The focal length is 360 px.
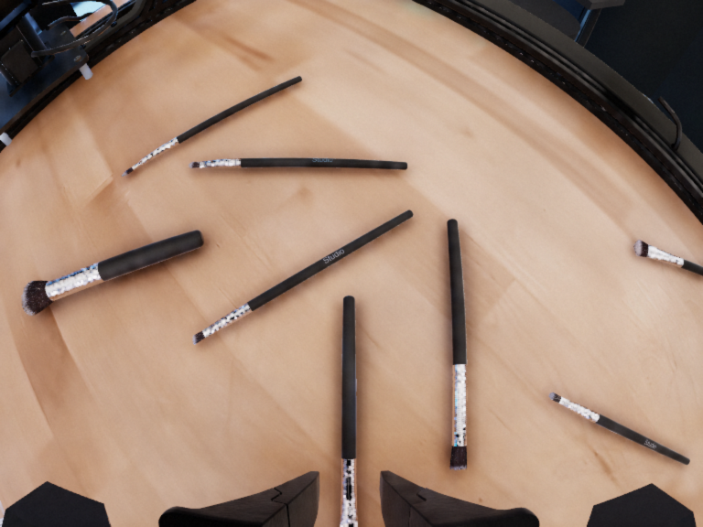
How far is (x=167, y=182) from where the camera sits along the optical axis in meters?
0.221

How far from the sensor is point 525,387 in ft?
0.568

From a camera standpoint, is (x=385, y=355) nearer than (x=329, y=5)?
Yes

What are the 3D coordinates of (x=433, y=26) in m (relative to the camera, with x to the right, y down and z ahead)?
(0.077, -0.222, 0.282)

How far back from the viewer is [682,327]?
180 millimetres

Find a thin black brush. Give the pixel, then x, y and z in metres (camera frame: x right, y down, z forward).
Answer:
[397, 221], at (0.026, -0.024, 0.203)

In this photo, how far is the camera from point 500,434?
16.5 cm

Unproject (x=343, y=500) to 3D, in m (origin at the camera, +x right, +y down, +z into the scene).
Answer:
(-0.004, 0.115, 0.149)

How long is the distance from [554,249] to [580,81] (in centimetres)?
16.2

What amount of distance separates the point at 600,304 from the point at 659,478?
0.432 ft

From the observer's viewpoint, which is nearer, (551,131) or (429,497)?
(429,497)

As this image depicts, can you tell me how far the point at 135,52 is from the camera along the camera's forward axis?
0.283 meters

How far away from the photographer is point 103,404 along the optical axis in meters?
0.168

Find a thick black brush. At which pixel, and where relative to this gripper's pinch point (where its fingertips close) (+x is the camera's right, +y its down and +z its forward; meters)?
(93,274), offset (-0.157, -0.085, 0.048)

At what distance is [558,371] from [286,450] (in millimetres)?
154

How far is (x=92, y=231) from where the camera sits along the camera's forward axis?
8.21 inches

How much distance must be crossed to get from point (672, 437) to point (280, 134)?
344 millimetres

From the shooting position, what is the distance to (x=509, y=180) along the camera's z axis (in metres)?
0.219

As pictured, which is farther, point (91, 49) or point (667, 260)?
point (91, 49)
